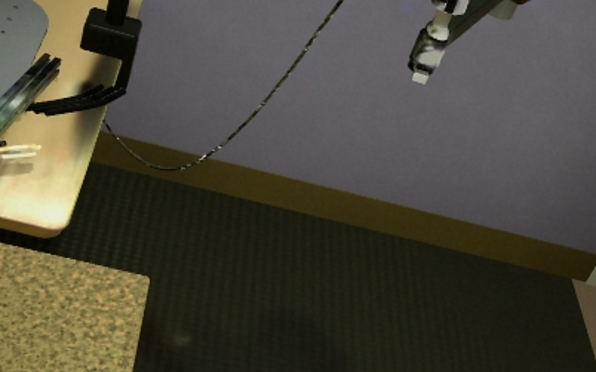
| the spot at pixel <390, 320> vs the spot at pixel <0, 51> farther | The spot at pixel <390, 320>. |
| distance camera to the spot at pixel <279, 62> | 259 cm. |
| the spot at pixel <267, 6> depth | 250 cm. |
